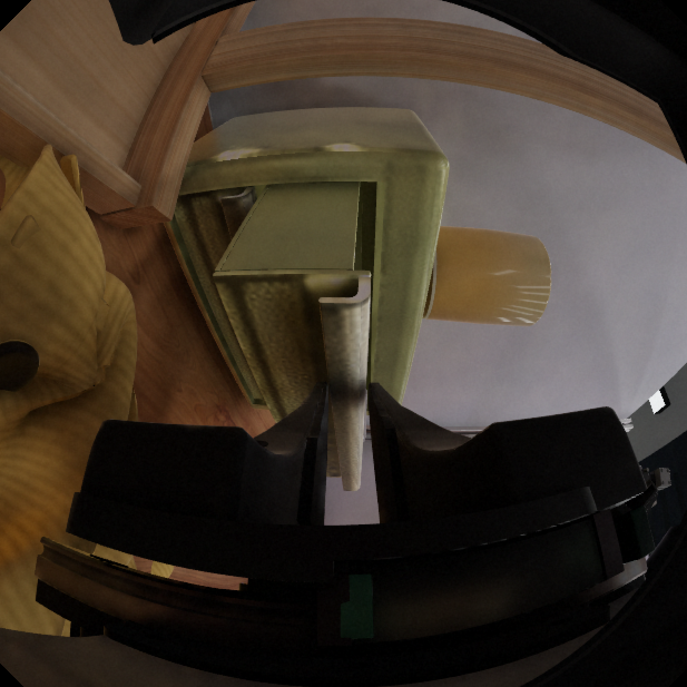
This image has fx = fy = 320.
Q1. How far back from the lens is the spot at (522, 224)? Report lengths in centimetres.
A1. 33.0

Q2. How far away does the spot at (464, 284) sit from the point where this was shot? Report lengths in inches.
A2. 8.3

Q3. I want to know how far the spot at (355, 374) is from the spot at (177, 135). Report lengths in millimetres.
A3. 145

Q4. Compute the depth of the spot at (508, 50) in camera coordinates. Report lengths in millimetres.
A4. 108

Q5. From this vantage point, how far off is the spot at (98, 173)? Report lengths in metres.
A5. 0.089

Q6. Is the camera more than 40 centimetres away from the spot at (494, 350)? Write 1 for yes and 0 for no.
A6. 1

